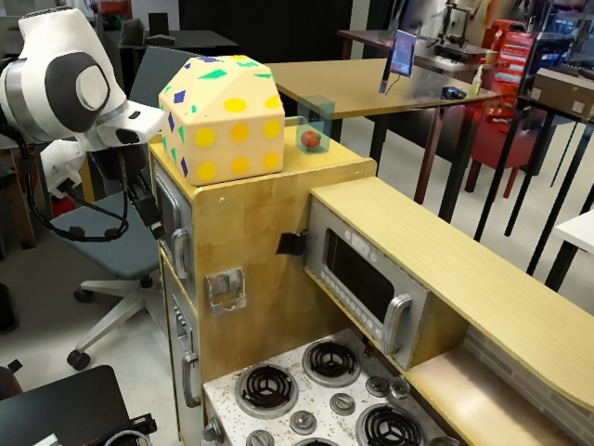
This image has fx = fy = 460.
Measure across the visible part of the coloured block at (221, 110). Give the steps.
True size ≈ 23.1 cm
Endpoints: (218, 56), (227, 181)
Size in pixels = sqrt((227 - 218)^2 + (181 - 56)^2) = 125 px
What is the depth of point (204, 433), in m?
0.920
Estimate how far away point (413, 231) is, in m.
0.753
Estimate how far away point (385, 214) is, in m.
0.798
